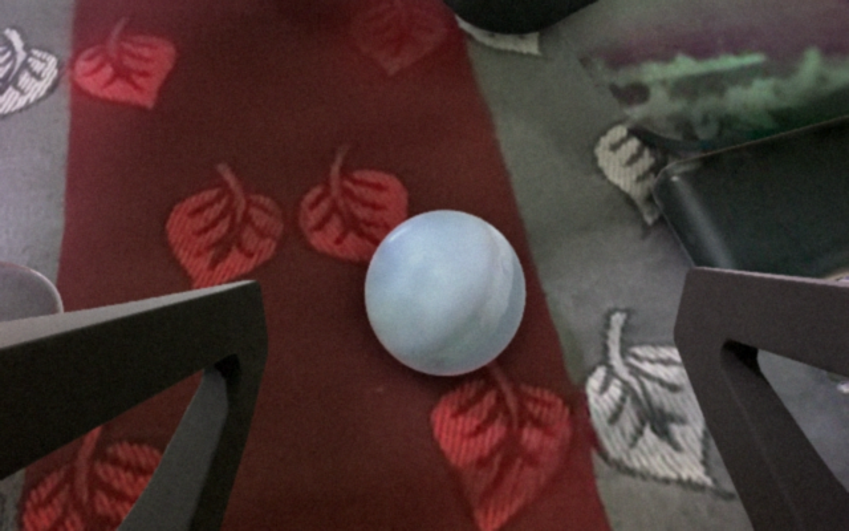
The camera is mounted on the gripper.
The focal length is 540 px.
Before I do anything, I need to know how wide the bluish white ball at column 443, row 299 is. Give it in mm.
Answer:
Roughly 57 mm.
